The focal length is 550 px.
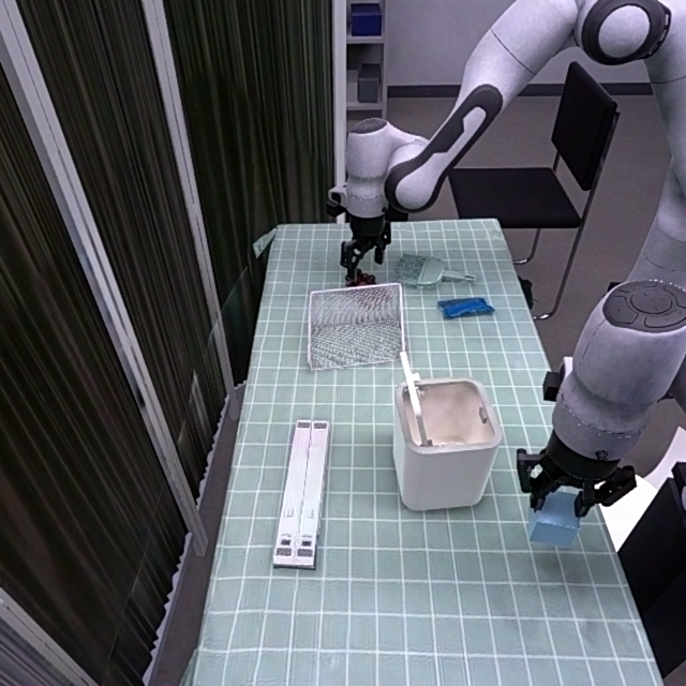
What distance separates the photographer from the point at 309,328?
3.669ft

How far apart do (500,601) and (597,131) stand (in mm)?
1563

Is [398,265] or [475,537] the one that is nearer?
[475,537]

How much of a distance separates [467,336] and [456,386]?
0.32 meters

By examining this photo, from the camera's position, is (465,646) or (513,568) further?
(513,568)

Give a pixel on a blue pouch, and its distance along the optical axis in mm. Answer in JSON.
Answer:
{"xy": [461, 307], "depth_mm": 1232}

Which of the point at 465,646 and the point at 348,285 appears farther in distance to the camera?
the point at 348,285

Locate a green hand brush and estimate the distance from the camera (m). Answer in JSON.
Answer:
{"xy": [427, 271], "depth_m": 1.344}

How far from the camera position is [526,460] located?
656mm

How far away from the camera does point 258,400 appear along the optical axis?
3.505ft

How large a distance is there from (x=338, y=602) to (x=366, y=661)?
8.5 cm

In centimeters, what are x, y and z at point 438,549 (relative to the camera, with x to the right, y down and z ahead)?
(14.6, 31.4, 84.3)

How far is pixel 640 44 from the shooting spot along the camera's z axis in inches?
32.07

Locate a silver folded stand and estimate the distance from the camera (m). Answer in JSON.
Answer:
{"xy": [297, 532], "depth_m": 0.850}

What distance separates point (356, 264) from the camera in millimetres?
1213

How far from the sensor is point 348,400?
1064 millimetres

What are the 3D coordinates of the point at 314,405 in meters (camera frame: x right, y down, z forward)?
(-0.054, 0.120, 1.056)

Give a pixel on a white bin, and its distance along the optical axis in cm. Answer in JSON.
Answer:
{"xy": [430, 476], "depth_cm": 81.7}

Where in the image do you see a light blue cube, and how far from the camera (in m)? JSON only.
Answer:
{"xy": [558, 519], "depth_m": 0.699}

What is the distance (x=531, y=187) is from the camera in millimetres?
2162

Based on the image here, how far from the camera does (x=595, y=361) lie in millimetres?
504

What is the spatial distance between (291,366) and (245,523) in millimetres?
353
